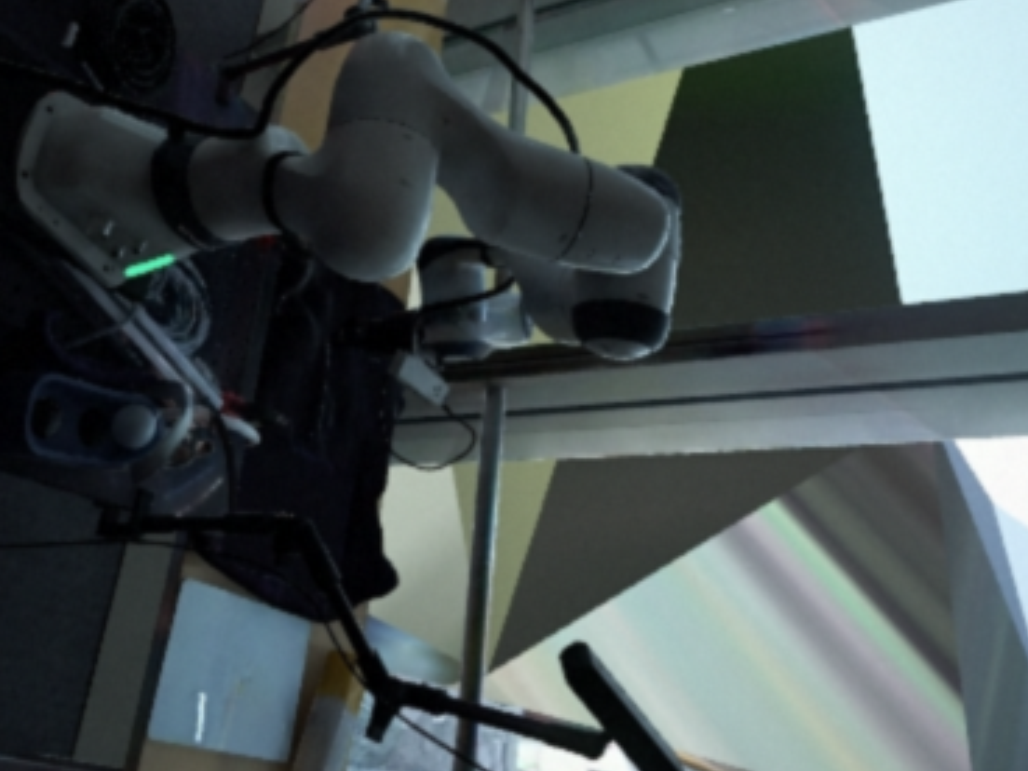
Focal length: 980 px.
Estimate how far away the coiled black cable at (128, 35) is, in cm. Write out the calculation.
True span ~ 13.4 cm
Edge pixels: (81, 18), (178, 54)
Span in the image = sqrt((178 - 81)**2 + (54 - 18)**2) = 103 px
Depth = focal length * true span / span in the image = 980 * 13.4 / 103 = 127.5 cm
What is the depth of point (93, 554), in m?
2.048
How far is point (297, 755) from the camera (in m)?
1.440
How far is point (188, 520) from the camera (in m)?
1.077
